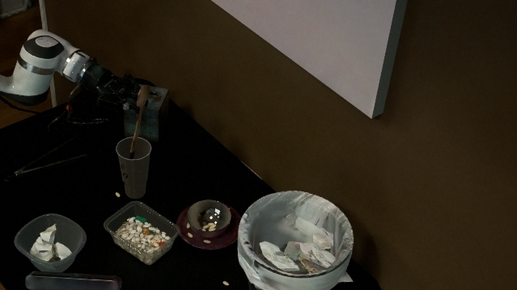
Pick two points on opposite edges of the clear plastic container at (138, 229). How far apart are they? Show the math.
Actual span ≈ 18.1 cm
Opposite edges: (114, 213), (169, 249)
Span in the image = sqrt((169 - 114)^2 + (249 - 213)^2) = 66 px
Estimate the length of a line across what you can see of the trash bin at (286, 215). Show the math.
Actual span ≈ 26.1 cm
Opposite edges: (239, 262), (349, 262)
Span in the image = 349 - 239 = 110 px
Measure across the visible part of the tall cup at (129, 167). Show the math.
Actual span ≈ 8.2 cm
Opposite edges: (119, 166), (148, 169)
Span in the image = sqrt((148 - 119)^2 + (169 - 166)^2) = 29 px
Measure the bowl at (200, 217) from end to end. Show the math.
Actual span ≈ 12.2 cm
Opposite edges: (187, 218), (231, 218)
Span in the image = 231 - 187 = 44 px
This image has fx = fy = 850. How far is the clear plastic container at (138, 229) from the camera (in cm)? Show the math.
Depth = focal length * actual span / span in the image = 850 * 18.1 / 66 = 233.1 cm
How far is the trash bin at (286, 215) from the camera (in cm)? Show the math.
Depth = focal length * actual span / span in the image = 850 * 26.1 / 110 = 201.7 cm
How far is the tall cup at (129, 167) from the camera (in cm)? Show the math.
Depth = focal length * actual span / span in the image = 850 * 8.2 / 29 = 240.3 cm
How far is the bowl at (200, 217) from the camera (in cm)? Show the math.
Depth = focal length * actual span / span in the image = 850 * 12.2 / 44 = 235.7 cm
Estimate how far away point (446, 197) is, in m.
1.98
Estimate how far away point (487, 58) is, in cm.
171.8
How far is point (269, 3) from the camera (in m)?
2.14
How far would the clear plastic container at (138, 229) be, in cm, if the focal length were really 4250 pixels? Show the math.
Depth = focal length * actual span / span in the image = 4250 * 18.1 / 66 = 1165.5 cm
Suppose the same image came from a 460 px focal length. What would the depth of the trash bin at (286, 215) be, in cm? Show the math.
Depth = focal length * actual span / span in the image = 460 * 26.1 / 110 = 109.1 cm
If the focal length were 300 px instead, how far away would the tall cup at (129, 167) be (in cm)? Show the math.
Depth = focal length * actual span / span in the image = 300 * 8.2 / 29 = 84.8 cm
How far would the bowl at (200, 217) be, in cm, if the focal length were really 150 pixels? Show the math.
Depth = focal length * actual span / span in the image = 150 * 12.2 / 44 = 41.6 cm
